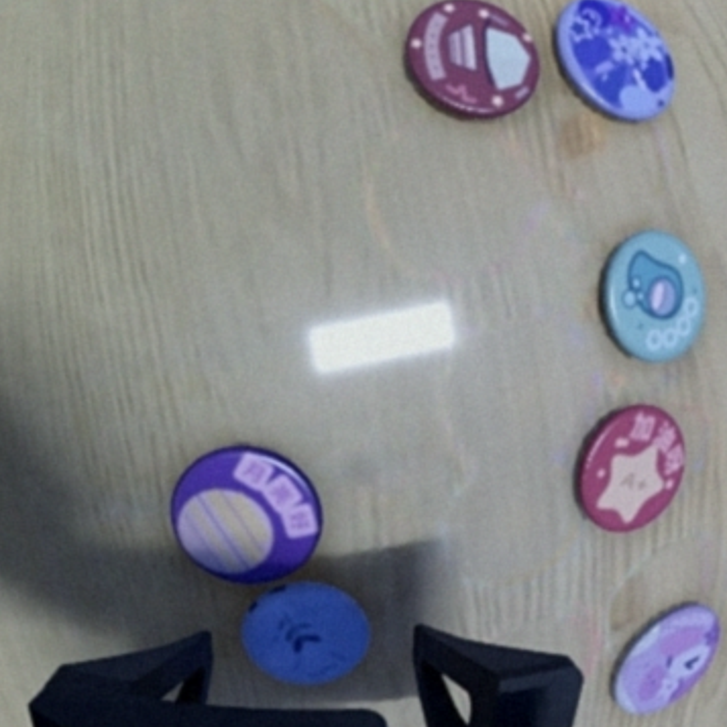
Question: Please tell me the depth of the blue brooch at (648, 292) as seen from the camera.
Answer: Around 182 mm.

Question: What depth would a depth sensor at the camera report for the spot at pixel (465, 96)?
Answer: Around 171 mm.

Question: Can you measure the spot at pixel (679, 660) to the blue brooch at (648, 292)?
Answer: Around 168 mm.

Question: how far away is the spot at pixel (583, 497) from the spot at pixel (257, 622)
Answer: Around 122 mm.

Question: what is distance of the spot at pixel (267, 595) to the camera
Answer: Around 175 mm.

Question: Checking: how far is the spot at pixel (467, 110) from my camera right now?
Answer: Around 171 mm.

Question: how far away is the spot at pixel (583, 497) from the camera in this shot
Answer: Around 185 mm.

